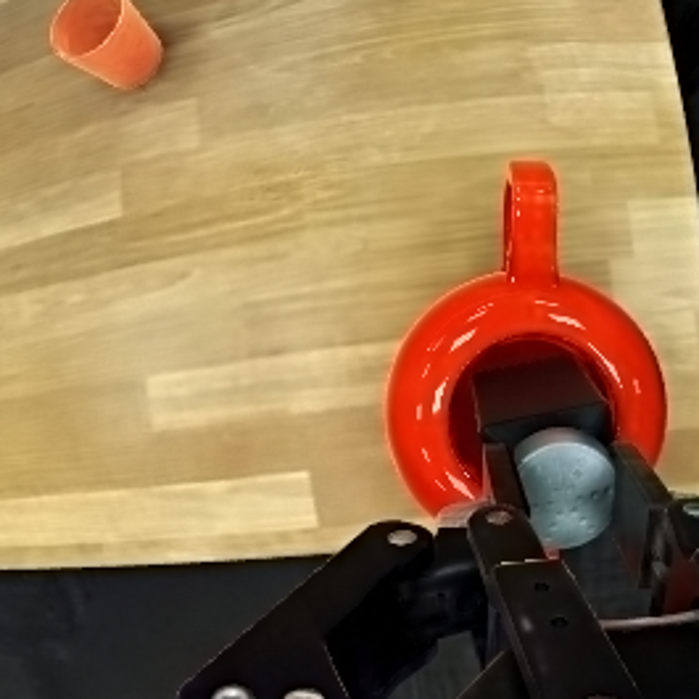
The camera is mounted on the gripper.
Q1. Estimate the camera's range to the orange plastic cup @ (101,14). (Unit: millimetres)
A1. around 291mm

Q2. Find the distance between pixel (67,149) and the camera. (Unit: millimetres)
A2. around 325mm

Q3. What's the camera's distance to pixel (170,307) (millimetres)?
A3. around 313mm

